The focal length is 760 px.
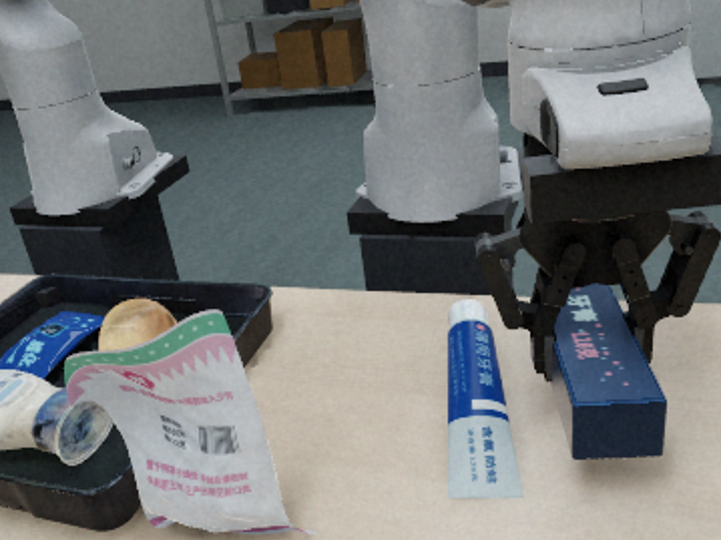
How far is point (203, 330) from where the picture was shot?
406 millimetres

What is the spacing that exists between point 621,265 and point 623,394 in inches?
2.93

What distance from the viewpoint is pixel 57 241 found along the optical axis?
3.276 ft

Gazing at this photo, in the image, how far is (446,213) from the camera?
803 mm

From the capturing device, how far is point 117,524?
47.7cm

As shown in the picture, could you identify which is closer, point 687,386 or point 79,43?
point 687,386

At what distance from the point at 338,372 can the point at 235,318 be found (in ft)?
0.44

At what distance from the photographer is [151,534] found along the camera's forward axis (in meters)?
0.47

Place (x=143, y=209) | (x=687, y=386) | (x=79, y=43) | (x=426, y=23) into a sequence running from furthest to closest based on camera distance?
1. (x=143, y=209)
2. (x=79, y=43)
3. (x=426, y=23)
4. (x=687, y=386)

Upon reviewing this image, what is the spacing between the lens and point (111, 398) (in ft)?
1.46

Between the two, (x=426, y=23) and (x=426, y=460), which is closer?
(x=426, y=460)

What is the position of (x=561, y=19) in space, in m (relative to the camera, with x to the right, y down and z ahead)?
(0.095, -0.120, 0.376)

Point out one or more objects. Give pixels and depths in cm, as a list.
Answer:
- squeeze bottle (33,420): 52.8 cm
- dark blue toothpaste box (615,388): 44.1 cm

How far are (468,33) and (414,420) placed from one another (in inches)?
15.78

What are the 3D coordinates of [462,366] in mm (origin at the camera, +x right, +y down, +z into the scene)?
(73, 70, 555)

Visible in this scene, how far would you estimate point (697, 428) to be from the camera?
20.13 inches

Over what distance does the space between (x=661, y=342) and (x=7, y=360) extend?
54.6 cm

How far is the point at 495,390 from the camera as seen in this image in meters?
0.54
